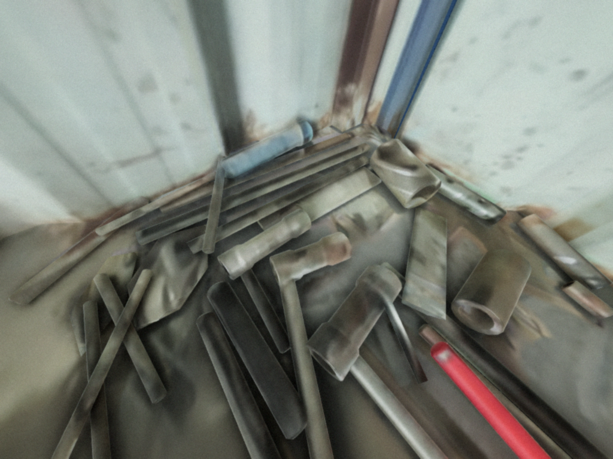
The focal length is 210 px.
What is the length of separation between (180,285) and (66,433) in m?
0.08

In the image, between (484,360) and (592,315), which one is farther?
(592,315)

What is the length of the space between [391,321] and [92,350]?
172 millimetres

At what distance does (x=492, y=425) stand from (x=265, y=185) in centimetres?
21.4

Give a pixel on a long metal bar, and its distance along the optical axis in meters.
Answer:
(309, 168), 0.226 meters

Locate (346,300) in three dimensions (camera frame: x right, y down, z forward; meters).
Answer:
(0.026, 0.046, 0.138)

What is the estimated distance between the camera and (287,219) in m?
0.17

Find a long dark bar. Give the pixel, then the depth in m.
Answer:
[537,411], 0.120 m

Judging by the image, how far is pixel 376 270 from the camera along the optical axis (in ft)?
0.48

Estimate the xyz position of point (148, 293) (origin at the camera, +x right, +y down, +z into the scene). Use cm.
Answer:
(-10.2, 4.1, 13.7)

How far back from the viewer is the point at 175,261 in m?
0.15

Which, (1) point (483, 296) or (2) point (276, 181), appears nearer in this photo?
(1) point (483, 296)

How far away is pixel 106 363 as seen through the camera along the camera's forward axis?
0.367ft

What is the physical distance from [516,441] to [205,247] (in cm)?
19.4

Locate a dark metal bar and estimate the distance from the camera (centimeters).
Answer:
[286, 400], 10.9 centimeters

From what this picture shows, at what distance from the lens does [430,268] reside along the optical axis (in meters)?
0.17

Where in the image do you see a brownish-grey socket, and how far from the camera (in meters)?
(491, 282), 0.144 meters

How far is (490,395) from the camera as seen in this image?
0.10 m

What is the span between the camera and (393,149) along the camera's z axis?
0.21 metres

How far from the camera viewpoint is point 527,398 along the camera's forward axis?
0.12 meters
